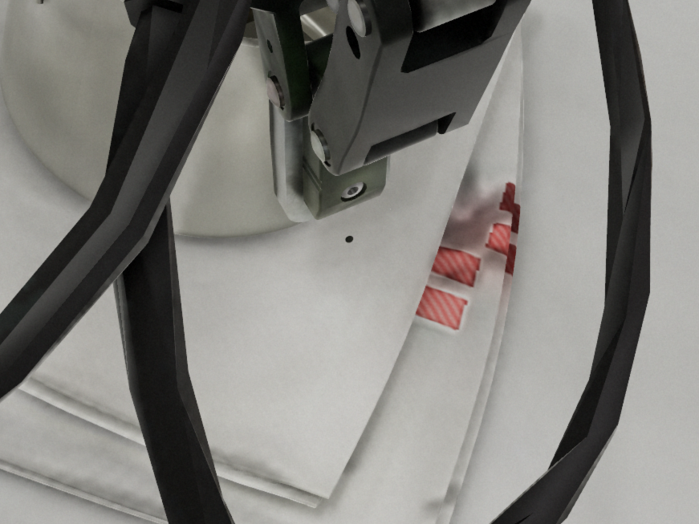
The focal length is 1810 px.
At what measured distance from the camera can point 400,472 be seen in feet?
1.25

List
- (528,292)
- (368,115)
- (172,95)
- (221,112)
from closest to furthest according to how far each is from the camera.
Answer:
1. (172,95)
2. (368,115)
3. (221,112)
4. (528,292)

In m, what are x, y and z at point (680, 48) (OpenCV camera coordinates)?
(0.092, -0.060, 0.503)

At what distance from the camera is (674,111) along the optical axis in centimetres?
48.5

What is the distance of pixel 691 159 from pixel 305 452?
16.1cm

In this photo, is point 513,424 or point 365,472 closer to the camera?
point 365,472

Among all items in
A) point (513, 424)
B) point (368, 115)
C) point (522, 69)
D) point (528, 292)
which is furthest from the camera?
point (522, 69)

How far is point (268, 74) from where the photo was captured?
31.1cm

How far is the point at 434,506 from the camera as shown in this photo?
0.38 m

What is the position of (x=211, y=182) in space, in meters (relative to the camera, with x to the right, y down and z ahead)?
(-0.029, -0.017, 0.381)

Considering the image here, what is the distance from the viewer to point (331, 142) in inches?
11.42

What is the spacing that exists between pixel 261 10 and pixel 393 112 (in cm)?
3.2

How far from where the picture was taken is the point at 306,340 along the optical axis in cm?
38.5

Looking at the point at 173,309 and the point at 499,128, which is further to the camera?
the point at 499,128

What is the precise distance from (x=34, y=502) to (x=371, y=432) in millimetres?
73

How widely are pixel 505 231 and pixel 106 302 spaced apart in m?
0.10

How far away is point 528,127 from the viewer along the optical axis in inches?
18.38

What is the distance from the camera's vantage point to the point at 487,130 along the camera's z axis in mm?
450

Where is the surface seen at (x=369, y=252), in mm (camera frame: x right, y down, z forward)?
(4, -2, 403)

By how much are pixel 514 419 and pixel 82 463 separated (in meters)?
0.10

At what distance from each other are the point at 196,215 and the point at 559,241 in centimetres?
10.1

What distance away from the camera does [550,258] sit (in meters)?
0.44

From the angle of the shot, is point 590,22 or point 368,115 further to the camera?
point 590,22
